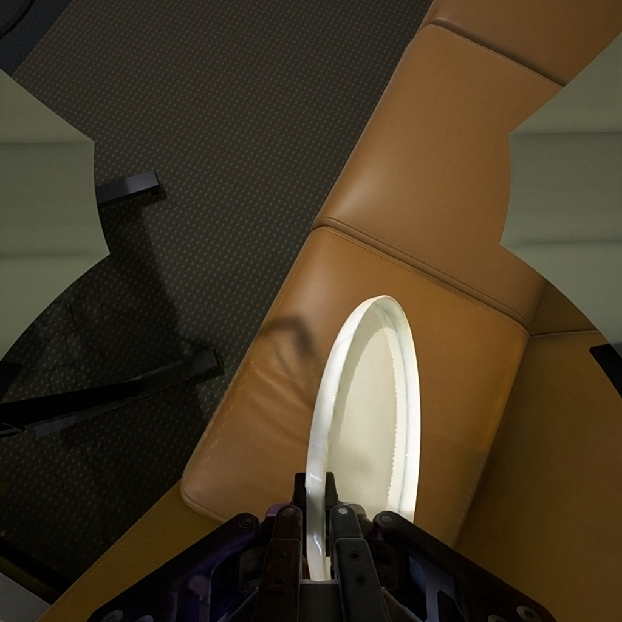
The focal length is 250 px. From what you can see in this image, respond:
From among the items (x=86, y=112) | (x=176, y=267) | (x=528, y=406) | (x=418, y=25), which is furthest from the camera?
(x=418, y=25)

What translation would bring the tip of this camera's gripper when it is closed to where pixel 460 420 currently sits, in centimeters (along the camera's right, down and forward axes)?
(27.3, 9.2, 31.2)

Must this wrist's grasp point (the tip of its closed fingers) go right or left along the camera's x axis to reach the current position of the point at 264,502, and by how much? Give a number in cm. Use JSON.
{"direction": "left", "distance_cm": 8.1}

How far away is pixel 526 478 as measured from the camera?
15.37 inches

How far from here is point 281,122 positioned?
1.062 meters

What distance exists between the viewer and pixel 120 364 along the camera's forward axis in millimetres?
912

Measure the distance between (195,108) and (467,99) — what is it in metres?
1.061

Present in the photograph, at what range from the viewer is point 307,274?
49.1 cm

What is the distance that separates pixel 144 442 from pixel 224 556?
1.016 metres

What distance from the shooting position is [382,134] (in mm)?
536

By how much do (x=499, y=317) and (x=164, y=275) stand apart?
3.457ft

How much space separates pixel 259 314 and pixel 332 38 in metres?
1.271

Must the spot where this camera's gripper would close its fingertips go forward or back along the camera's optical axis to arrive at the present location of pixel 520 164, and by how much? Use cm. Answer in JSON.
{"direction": "back", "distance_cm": 14.3}

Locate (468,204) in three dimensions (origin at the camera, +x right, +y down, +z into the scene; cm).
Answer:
(32.1, -21.8, 51.8)

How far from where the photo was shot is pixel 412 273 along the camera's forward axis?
0.516m

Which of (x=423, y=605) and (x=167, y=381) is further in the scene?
(x=167, y=381)

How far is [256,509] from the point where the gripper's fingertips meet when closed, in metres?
0.372

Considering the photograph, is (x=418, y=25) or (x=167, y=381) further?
(x=418, y=25)

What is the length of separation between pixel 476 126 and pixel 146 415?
4.087 ft

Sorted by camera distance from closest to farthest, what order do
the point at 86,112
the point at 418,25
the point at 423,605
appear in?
the point at 423,605, the point at 86,112, the point at 418,25

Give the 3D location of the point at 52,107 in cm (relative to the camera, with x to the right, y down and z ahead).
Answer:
(-109.5, -86.3, 107.3)

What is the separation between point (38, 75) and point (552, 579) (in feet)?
7.045

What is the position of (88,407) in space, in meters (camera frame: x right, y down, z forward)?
(-0.556, 0.241, 0.633)

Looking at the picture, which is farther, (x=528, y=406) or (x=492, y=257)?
(x=492, y=257)

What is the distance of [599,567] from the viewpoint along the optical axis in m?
0.280

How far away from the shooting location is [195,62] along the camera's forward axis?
1.107m

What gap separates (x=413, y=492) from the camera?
0.304m
